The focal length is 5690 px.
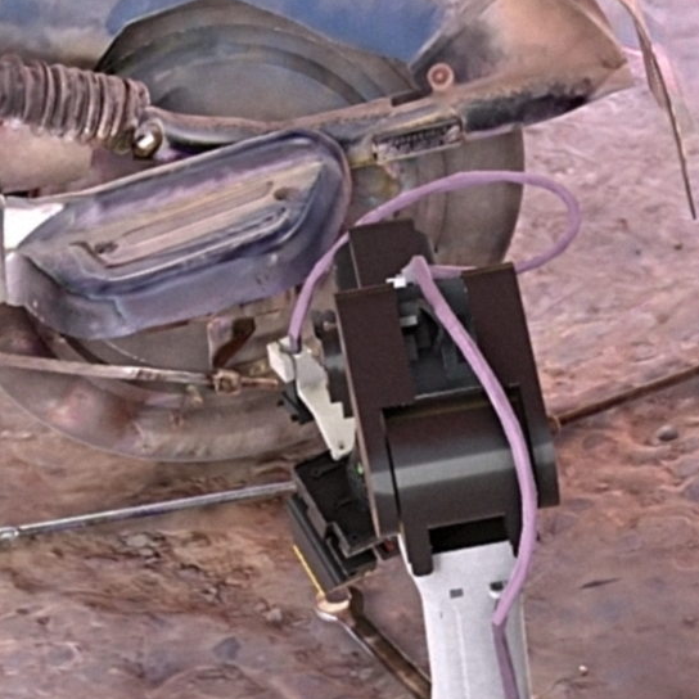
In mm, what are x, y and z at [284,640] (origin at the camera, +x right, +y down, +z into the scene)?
(-38, 171, 3339)

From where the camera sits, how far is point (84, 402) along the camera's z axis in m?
3.44

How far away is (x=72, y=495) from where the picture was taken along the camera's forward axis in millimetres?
3499

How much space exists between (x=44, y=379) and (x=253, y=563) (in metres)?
0.17

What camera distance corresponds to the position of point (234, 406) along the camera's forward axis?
11.405ft

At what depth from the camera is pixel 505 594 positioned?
2800mm

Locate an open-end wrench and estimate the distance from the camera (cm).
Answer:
(355, 616), 333.9 cm

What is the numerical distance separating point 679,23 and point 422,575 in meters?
1.14

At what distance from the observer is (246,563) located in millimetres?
3416

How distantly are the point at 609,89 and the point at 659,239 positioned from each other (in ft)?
1.04

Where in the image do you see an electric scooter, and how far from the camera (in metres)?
(131,1), 3.270 metres

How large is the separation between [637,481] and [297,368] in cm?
32.7

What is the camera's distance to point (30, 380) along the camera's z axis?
342.9 cm

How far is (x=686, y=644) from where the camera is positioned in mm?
3289

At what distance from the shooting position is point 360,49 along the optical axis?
10.877 feet

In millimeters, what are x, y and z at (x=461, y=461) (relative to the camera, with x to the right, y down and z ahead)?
(54, 54, 2759)
